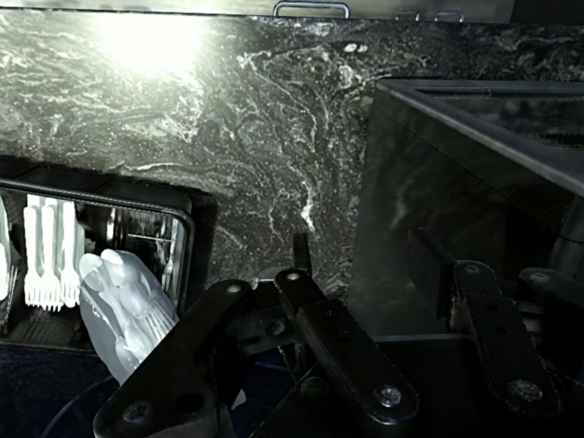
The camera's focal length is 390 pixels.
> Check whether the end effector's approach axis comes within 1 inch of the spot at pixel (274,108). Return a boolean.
false
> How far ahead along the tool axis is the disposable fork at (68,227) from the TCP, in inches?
About 10.9 inches, forward only.
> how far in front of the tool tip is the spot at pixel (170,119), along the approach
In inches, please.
12.8 inches from the fingertips.
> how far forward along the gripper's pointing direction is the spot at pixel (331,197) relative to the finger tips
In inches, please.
Estimated 13.9 inches.
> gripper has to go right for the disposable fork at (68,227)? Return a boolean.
false
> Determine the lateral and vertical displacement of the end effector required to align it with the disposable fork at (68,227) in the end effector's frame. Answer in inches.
Shift 11.2 inches left and 3.8 inches down.
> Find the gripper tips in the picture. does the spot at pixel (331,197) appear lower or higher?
In the picture, the spot at pixel (331,197) appears higher than the gripper tips.
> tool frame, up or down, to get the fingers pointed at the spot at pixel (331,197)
Move down.
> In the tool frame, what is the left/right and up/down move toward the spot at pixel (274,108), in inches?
Go 1.7 inches left and 1.4 inches up.
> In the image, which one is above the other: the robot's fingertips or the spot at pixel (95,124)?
The spot at pixel (95,124) appears above the robot's fingertips in the image.
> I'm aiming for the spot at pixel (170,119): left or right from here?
For the spot at pixel (170,119), it's left.
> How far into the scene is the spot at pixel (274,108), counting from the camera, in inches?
Somewhere near 18.6 inches.
